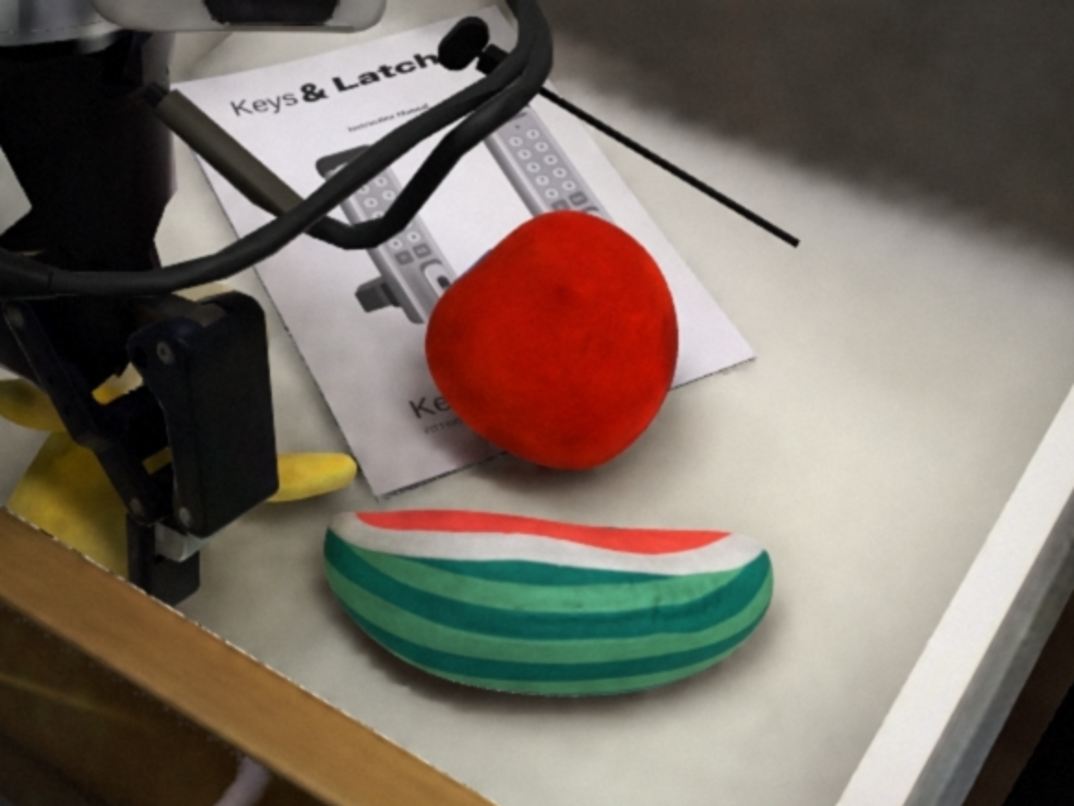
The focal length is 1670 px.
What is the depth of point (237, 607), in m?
0.520
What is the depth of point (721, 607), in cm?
48.3
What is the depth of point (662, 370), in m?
0.514
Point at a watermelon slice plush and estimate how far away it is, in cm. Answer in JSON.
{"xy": [609, 614], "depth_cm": 46.8}
